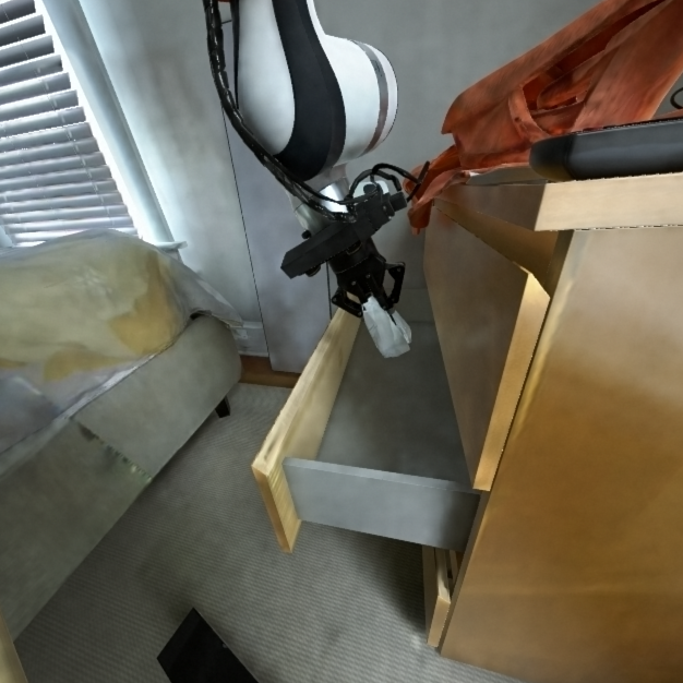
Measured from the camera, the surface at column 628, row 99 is twenty-one centimetres away.
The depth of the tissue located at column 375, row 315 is forty-one centimetres.
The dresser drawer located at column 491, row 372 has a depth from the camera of twenty-one centimetres.
